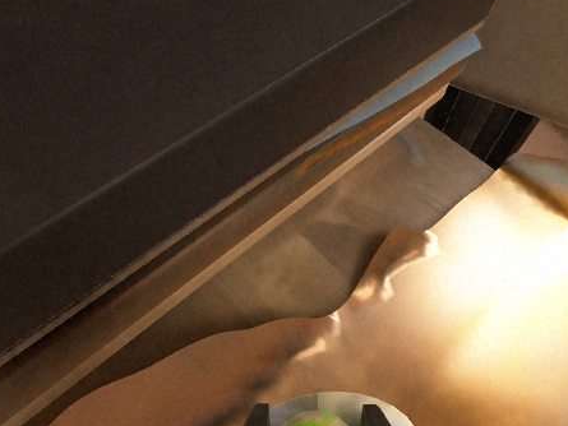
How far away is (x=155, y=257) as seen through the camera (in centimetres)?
11.9

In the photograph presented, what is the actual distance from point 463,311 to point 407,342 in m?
0.031

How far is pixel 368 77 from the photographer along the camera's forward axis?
0.131 meters

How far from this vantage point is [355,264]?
8.29 inches

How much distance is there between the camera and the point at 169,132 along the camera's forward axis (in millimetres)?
95

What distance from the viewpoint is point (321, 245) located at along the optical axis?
21.6 cm

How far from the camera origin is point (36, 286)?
3.69 inches

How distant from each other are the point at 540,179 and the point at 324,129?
0.164 meters

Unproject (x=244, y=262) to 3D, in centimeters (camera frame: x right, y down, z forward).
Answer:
(-1.9, 2.4, 21.2)

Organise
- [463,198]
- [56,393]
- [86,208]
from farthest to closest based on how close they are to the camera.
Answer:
[463,198] > [56,393] > [86,208]

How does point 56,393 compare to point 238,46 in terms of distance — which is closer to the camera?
point 238,46

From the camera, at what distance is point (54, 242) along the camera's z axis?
0.289ft

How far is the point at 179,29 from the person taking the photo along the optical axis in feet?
0.366

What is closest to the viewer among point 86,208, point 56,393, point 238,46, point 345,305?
point 86,208

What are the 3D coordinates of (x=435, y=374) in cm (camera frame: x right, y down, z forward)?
(6.5, 6.8, 18.1)

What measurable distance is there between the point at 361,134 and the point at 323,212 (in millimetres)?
82

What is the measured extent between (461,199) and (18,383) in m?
0.208

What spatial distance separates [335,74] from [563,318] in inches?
6.32

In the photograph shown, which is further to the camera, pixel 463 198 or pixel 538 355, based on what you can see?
pixel 463 198

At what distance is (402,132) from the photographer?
253 millimetres

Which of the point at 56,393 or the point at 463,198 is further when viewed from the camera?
the point at 463,198

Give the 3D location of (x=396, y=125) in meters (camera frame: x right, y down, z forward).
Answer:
(0.047, -0.037, 0.176)

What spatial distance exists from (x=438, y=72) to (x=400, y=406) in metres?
0.134
